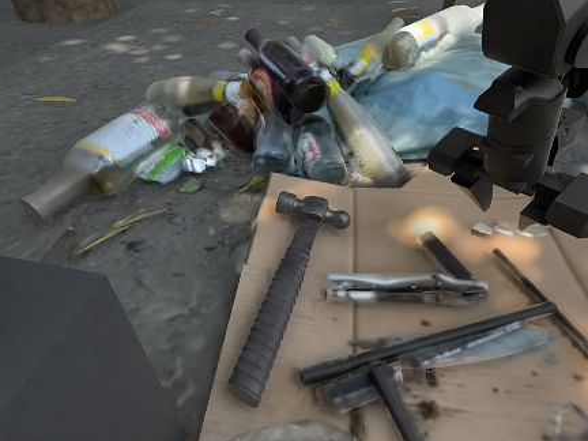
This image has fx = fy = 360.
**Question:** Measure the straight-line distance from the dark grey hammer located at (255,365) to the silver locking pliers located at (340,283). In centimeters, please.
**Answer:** The dark grey hammer located at (255,365) and the silver locking pliers located at (340,283) are 15.7cm apart.

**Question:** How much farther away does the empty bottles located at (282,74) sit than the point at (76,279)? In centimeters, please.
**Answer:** Along the optical axis, the empty bottles located at (282,74) is offset behind the point at (76,279) by 45.7cm.

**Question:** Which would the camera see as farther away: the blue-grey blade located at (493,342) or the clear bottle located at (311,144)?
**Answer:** Ranking the blue-grey blade located at (493,342) and the clear bottle located at (311,144) by depth, the farther comes out as the clear bottle.

